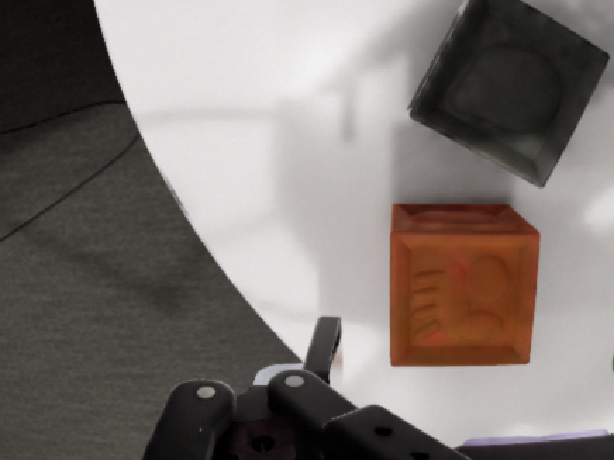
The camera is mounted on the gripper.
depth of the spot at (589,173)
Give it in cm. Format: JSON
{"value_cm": 21.8}
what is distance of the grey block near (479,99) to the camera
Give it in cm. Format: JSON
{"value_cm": 16.8}
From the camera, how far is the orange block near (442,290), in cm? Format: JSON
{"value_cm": 18.9}
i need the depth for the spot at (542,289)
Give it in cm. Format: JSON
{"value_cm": 23.5}
